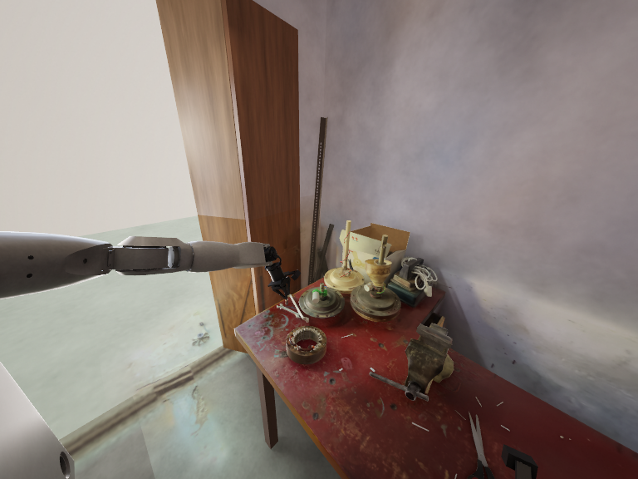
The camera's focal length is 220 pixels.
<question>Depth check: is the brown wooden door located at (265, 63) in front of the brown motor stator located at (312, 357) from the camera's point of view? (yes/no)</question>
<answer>No</answer>
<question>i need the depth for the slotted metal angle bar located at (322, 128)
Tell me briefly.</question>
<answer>59.8 in from the camera.</answer>
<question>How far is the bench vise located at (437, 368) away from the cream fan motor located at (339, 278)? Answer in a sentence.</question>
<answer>It comes to 22.8 in.</answer>
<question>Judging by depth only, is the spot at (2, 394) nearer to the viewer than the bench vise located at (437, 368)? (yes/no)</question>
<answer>Yes</answer>
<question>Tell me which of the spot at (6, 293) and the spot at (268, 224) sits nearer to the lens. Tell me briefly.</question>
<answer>The spot at (6, 293), I think.</answer>
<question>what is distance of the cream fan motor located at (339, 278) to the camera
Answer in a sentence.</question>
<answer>I'd estimate 43.1 in.</answer>
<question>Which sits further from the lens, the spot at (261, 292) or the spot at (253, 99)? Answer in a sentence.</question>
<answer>The farther one is the spot at (261, 292).</answer>
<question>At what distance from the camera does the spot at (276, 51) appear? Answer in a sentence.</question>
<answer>Its depth is about 43.3 in.</answer>
